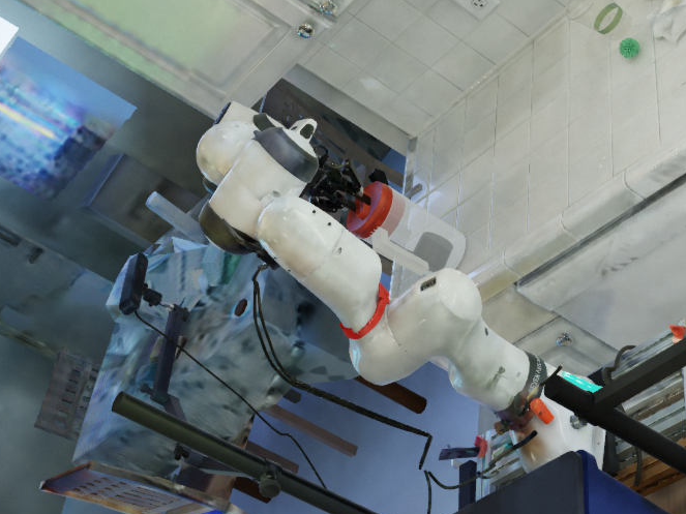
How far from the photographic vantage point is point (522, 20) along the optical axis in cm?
273.0

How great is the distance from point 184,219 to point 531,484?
2774 millimetres

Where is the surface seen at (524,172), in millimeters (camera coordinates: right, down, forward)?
(369, -173, 2514)

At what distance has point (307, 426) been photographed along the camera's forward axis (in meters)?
4.331

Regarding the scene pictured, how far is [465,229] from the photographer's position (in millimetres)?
2602

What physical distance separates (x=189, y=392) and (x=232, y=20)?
1.901 meters

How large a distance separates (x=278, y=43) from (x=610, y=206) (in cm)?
73.3

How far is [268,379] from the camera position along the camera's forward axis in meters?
3.964

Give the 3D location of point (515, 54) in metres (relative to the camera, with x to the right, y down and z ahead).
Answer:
(0.392, -0.460, 2.798)

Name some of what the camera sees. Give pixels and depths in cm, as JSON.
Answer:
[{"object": "translucent plastic jug", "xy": [413, 240], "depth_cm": 249.0}, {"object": "crumpled white tissue", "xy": [677, 24], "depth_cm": 228.8}, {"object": "red round container", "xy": [374, 218], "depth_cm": 245.5}]

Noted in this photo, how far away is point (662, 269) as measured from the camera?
2362 millimetres

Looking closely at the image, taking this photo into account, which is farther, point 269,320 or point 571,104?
point 269,320

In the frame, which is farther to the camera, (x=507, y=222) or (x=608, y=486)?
(x=507, y=222)

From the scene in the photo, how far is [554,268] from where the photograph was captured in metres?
2.389

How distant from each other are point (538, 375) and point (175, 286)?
2.329 metres

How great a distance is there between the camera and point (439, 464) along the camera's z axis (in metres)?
3.945

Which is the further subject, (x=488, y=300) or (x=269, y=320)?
(x=269, y=320)

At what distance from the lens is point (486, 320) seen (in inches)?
100.84
